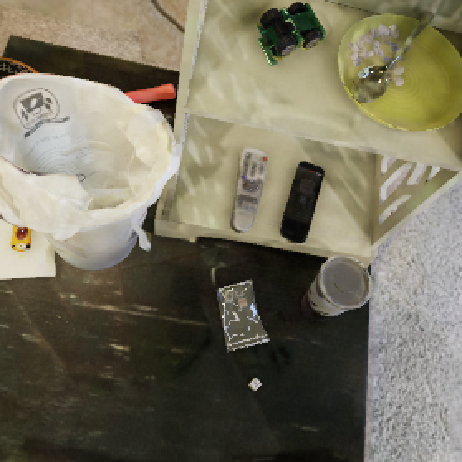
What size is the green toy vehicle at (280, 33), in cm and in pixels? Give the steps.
Actual span ~ 8.2 cm
Edge pixels: (258, 43), (316, 17)
Span in pixels = sqrt((316 - 258)**2 + (43 - 17)**2) = 64 px
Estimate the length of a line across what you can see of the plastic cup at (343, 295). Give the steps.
Actual span ~ 8.9 cm
Edge pixels: (314, 278), (362, 306)
Span in pixels = sqrt((362 - 314)**2 + (306 - 278)**2) = 56 px
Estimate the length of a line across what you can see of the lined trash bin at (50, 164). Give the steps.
Actual span ~ 22.4 cm
Edge pixels: (55, 240), (94, 83)
Span in pixels = sqrt((94 - 55)**2 + (240 - 83)**2) = 162 px
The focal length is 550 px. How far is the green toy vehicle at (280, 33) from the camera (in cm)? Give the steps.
Depth = focal length * actual span / span in pixels = 550 * 8.2 / 64 = 70.5 cm
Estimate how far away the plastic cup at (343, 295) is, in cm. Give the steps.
Depth = focal length * actual span / span in pixels = 550 * 8.9 / 56 = 87.4 cm
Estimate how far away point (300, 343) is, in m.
1.002
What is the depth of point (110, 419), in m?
0.900
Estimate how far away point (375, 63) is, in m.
0.745
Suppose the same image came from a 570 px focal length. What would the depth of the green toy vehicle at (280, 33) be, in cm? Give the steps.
Depth = focal length * actual span / span in pixels = 570 * 8.2 / 64 = 73.0 cm
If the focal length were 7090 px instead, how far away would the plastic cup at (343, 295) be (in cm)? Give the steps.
Depth = focal length * actual span / span in pixels = 7090 * 8.9 / 56 = 1126.8 cm
